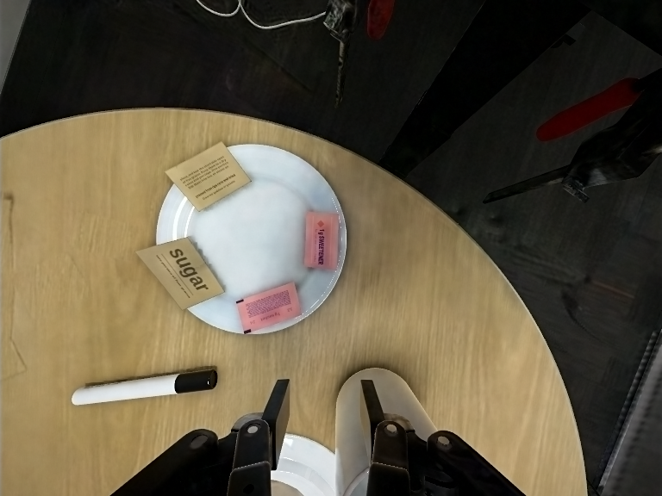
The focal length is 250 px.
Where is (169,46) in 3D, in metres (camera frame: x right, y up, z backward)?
(-0.612, 0.766, -0.961)

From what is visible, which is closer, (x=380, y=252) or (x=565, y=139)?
(x=380, y=252)

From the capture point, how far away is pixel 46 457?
0.270 m

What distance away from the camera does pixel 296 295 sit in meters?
0.255

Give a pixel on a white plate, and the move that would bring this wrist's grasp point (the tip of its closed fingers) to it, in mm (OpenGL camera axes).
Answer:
[240,258], offset (-90, 73, -118)

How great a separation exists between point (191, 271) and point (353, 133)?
2.920ft

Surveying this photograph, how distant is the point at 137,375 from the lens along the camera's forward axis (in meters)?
0.268

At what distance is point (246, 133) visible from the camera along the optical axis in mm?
262

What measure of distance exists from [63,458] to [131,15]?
4.532 ft

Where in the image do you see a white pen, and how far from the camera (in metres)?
[109,393], 0.252 metres

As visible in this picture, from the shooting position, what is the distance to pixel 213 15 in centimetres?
95.9

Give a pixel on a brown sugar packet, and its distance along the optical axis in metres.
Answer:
[177,254], 0.253 metres

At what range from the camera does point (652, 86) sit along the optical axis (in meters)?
0.164

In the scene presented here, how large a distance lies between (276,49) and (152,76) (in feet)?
1.584

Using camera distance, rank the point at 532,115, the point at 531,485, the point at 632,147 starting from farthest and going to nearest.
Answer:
the point at 532,115
the point at 531,485
the point at 632,147

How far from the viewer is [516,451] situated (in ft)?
0.897

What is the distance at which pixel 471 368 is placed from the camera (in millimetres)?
271

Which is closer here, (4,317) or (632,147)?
(632,147)

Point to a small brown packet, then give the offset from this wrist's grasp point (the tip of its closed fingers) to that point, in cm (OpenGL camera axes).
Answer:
[204,178], offset (-12.0, 15.2, -10.3)

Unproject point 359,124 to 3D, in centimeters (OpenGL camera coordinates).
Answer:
(10.8, 47.6, -97.6)

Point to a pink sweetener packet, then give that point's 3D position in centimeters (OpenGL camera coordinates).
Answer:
(316, 229), at (-1.4, 1.8, -25.3)

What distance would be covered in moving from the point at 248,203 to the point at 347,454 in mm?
228
